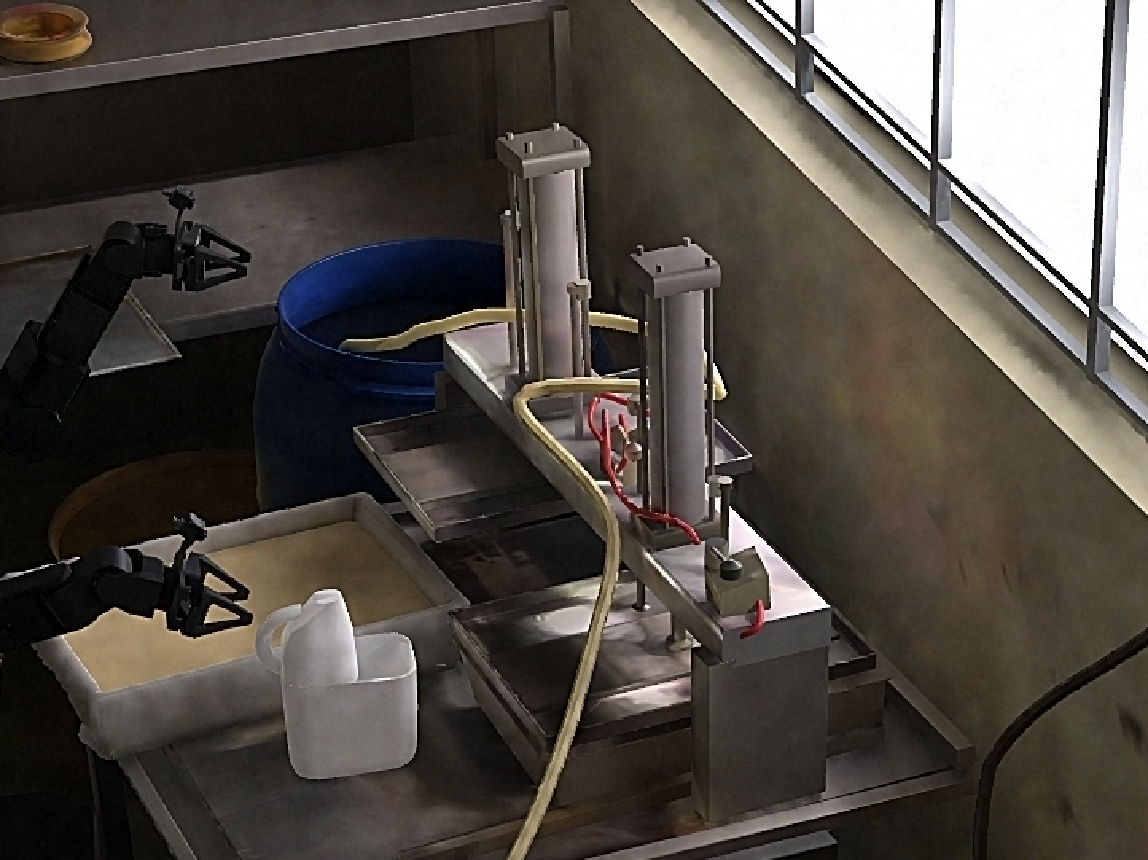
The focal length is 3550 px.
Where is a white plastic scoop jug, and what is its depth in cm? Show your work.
Pixel: (341, 723)
Endpoints: (316, 592), (372, 772)
Size in pixels = √((372 − 316)² + (772 − 592)²) = 189 px
Actual size ≈ 25.2 cm
Distance = focal length × actual size ÷ size in pixels = 3550 × 25.2 ÷ 189 = 473.3 cm
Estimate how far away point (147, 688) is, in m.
4.583
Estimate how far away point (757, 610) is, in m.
4.366
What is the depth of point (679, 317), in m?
4.366
